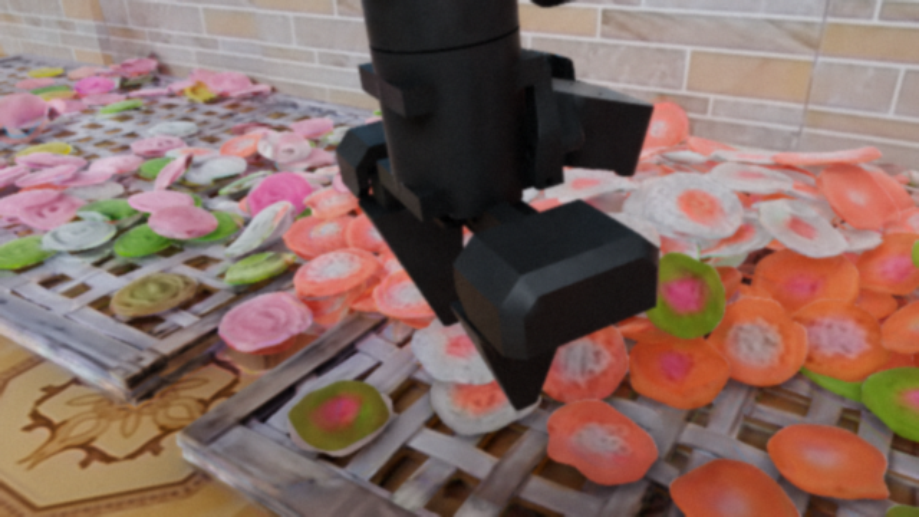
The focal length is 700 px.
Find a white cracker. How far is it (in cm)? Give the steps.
Position in the image: (694, 211)
Endpoints: (647, 197), (742, 212)
Size in pixels = √((742 − 647)² + (212 − 197)²) = 96 px
Physical size ≈ 6.9 cm
Distance = focal length × physical size ÷ size in pixels = 700 × 6.9 ÷ 96 = 50.3 cm
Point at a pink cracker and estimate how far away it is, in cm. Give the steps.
Position in the image: (127, 66)
Endpoints: (74, 85), (157, 68)
Size in pixels = √((157 − 74)² + (85 − 68)²) = 85 px
Physical size ≈ 13.9 cm
Distance = focal length × physical size ÷ size in pixels = 700 × 13.9 ÷ 85 = 114.5 cm
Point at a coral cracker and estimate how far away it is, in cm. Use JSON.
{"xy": [868, 203], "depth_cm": 54.0}
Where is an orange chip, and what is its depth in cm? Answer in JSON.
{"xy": [855, 460], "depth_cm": 39.2}
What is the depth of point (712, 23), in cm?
74.6
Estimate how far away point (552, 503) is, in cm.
37.7
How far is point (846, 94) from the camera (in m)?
0.706
